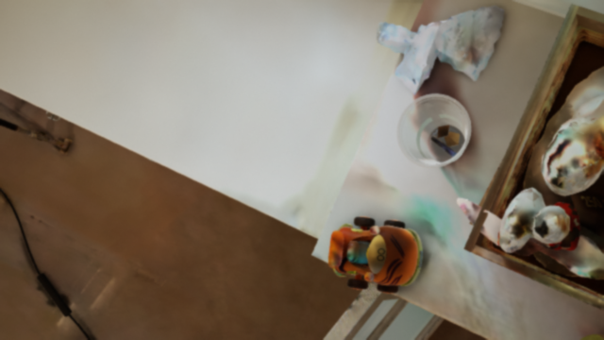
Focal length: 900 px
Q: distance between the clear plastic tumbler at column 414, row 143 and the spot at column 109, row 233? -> 5.2 feet
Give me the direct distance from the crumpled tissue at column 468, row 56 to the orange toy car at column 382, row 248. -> 0.9 feet
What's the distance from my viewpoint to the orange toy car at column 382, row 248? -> 3.9 feet
